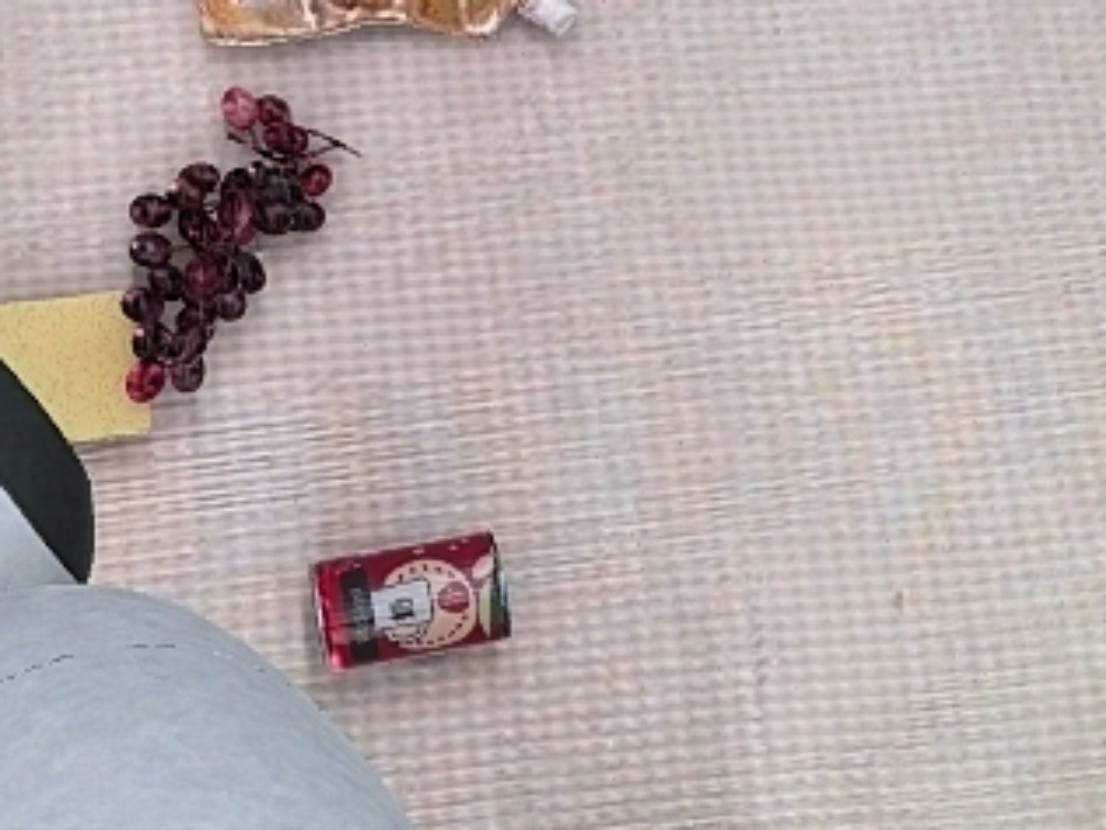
[request] I want to know how far the red drink can is from the camera.
[a] 87.4 centimeters
[b] 48.1 centimeters
[reply] a
[request] How about the red drink can, does it exceed 2.8 centimeters across?
[a] No
[b] Yes
[reply] b
[request] Please estimate the real-world length of the red drink can, taking its longest visible dimension.
[a] 5.4 centimeters
[b] 8.5 centimeters
[c] 3.4 centimeters
[d] 2.2 centimeters
[reply] b
